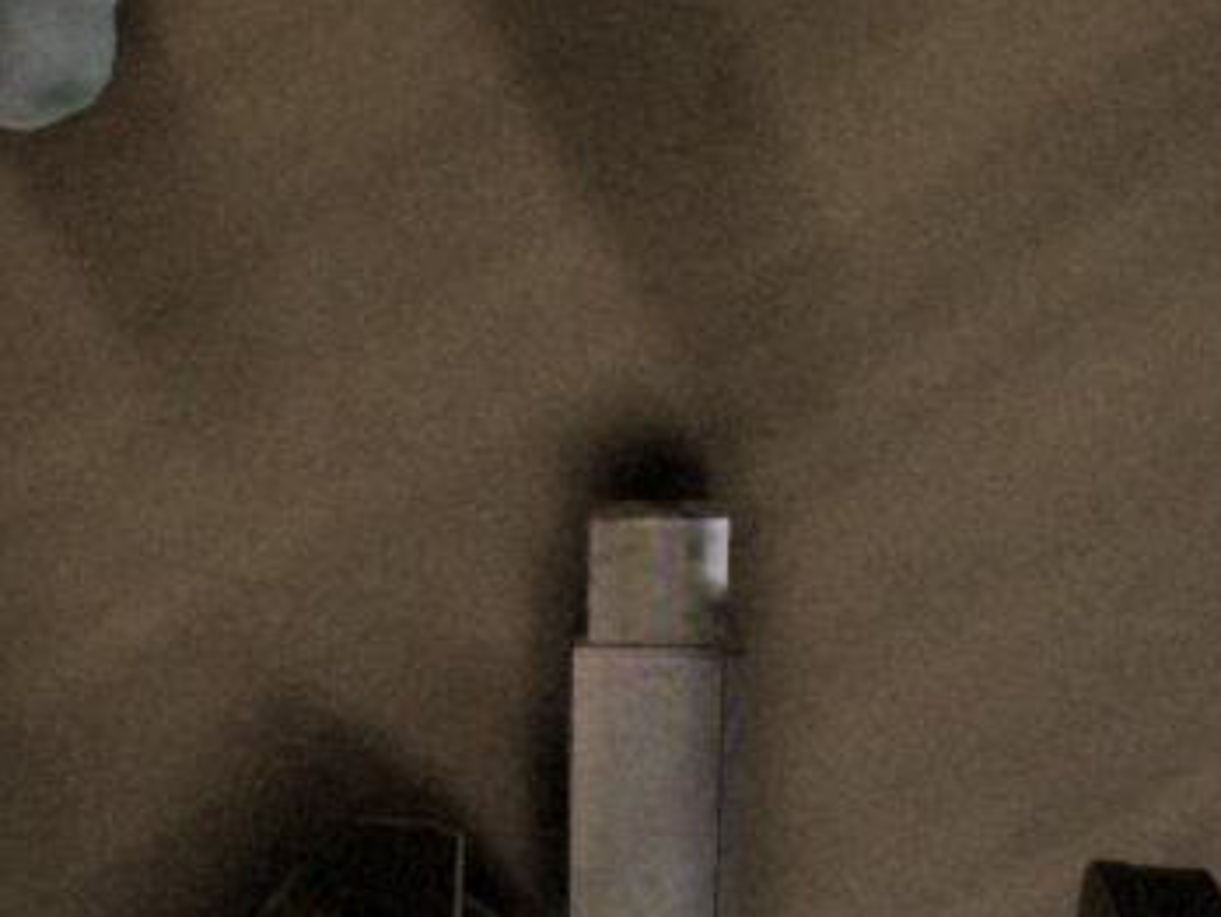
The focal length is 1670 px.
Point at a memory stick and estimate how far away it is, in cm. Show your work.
Pixel: (638, 845)
Edges: (567, 790), (741, 795)
Size in the image = sqrt((741 - 567)**2 + (795 - 790)**2) = 174 px
True size ~ 1.5 cm
Depth = focal length * true size / size in the image = 1670 * 1.5 / 174 = 14.4 cm
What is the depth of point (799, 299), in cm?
14.2
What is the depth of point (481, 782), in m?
0.15
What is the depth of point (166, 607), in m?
0.15
